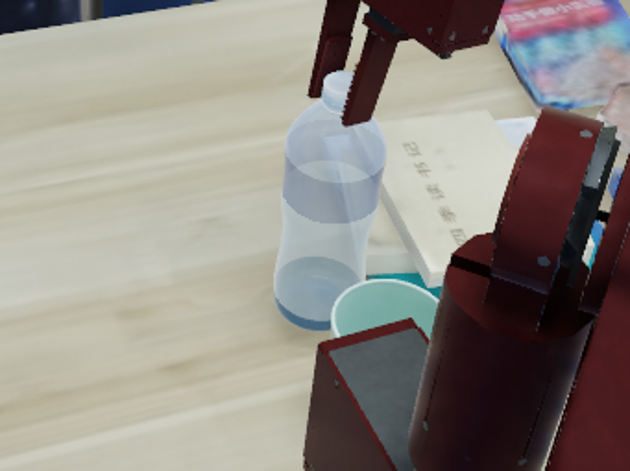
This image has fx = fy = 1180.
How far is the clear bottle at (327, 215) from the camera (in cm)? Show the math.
Actual size ≈ 6.3 cm
Edges: (281, 208), (372, 223)
Apparent size = sqrt((372 - 281)^2 + (223 - 208)^2) = 92 px
Depth = focal length * actual size / apparent size = 1180 * 6.3 / 92 = 80.8 cm
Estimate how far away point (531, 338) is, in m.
0.341
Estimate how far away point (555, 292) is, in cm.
35.5
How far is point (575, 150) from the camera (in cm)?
31.3
